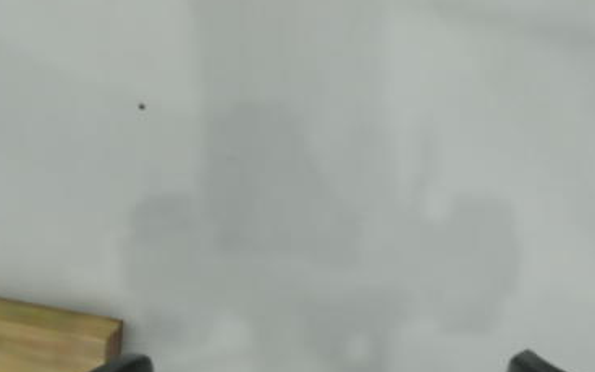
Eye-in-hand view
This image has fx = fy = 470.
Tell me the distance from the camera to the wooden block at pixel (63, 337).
7.1 inches

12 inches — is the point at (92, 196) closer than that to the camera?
Yes

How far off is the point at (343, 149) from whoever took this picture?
6.6 inches

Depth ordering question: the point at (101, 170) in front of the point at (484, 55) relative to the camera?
No

